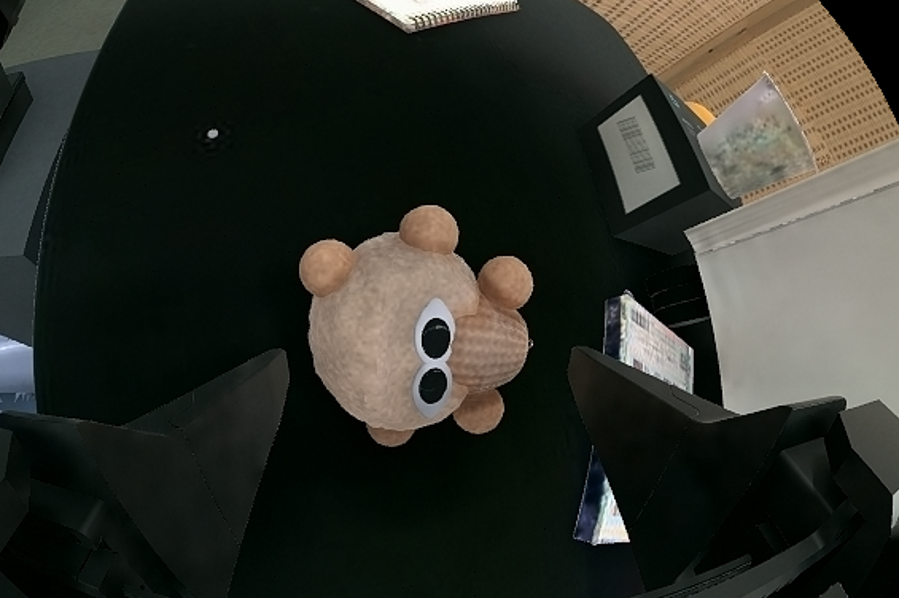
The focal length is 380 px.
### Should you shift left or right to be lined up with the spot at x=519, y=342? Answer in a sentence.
For alignment with the spot at x=519, y=342, the direction of travel is right.

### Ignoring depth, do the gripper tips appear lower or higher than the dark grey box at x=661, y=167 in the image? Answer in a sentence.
The gripper tips are lower in the image.

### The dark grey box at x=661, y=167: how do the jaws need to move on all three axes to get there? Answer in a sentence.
To touch the dark grey box at x=661, y=167, the robot must shift its gripper 164 millimeters to the right, 75 millimeters up and 130 millimeters forward.

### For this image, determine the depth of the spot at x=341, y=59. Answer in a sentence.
From the lens, the spot at x=341, y=59 is about 175 millimeters away.

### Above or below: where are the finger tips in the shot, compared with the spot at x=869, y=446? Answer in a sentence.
The finger tips appear above the spot at x=869, y=446 in the shot.

